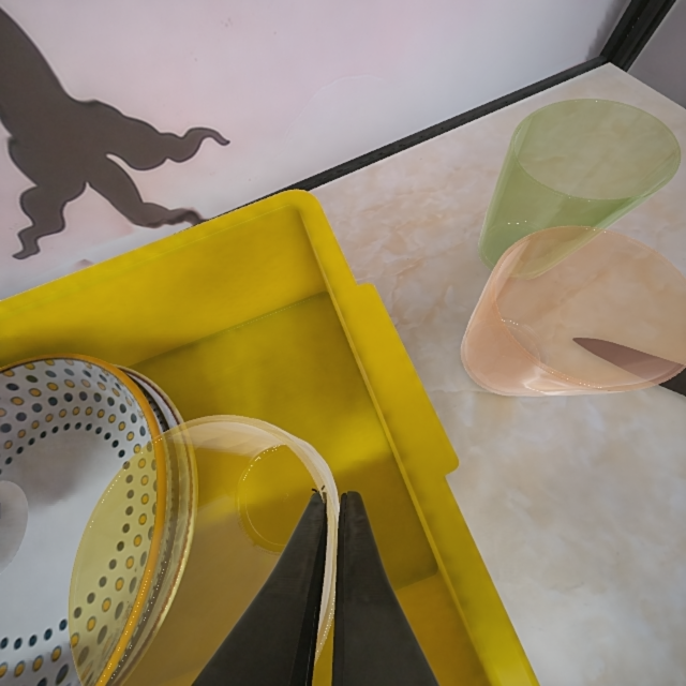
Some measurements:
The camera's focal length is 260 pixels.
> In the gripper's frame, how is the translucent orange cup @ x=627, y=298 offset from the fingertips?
15.3 cm right, 5.8 cm up, 7.9 cm forward
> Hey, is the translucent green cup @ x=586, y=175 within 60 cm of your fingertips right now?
yep
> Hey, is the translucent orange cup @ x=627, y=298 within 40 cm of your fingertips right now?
yep
